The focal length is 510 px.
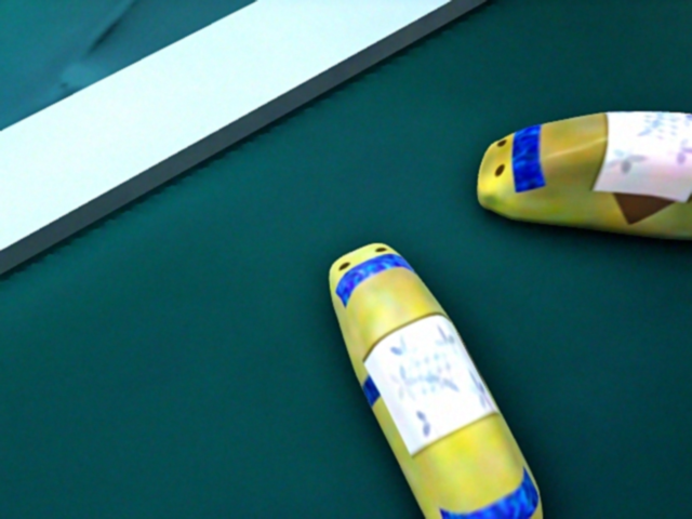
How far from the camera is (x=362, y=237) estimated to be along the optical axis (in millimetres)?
173

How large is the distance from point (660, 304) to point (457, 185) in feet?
0.238

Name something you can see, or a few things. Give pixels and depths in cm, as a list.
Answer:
- yellow oblong block (630, 167): 14.1 cm
- yellow rounded block (414, 341): 11.9 cm

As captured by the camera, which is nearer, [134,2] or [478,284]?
[478,284]

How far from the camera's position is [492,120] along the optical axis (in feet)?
0.623

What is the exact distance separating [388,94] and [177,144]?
82 mm

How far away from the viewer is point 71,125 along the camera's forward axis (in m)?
0.193

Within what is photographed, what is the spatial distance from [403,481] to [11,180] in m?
0.169

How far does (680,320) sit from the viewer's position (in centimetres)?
15.2

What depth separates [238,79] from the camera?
7.72 inches

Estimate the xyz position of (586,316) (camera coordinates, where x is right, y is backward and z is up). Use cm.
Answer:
(7.3, -15.5, -1.7)

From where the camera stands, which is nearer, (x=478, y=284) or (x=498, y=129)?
(x=478, y=284)

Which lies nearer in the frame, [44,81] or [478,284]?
[478,284]

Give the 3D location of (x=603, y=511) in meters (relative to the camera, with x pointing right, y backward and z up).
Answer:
(0.067, -0.133, -0.065)

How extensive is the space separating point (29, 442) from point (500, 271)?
0.502ft

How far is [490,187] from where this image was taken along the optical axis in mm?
163

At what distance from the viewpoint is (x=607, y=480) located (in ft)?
0.445

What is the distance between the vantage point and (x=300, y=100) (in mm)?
199
